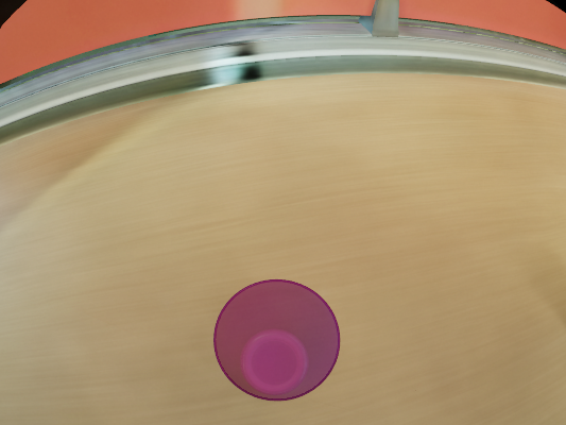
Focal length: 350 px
the purple plastic cup at pixel [267, 320] width across (cm): 7.9
